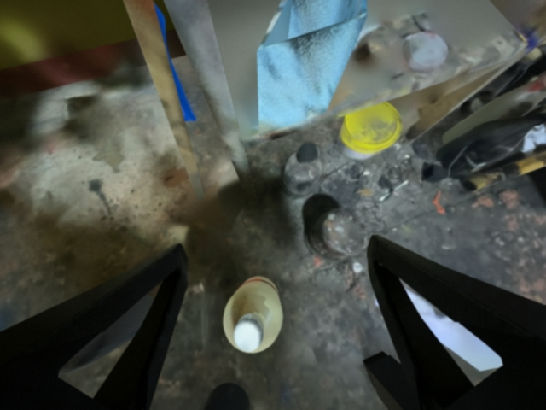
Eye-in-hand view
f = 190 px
How far does pixel (x=464, y=309) sit from the beige board at (x=157, y=55)? Answer: 0.187 m
Depth ordering question: the dark grey container at (x=344, y=229) in front of the pale disc at (x=420, y=54) relative to the camera? Yes or no? Answer: No
Say whether the beige board at (x=157, y=55) sits closer to the lens than pixel (x=130, y=371) does. Yes or no? Answer: No
Could you check if the light blue container at (x=310, y=81) is closer to the camera than 0.06 m? Yes or no? Answer: No
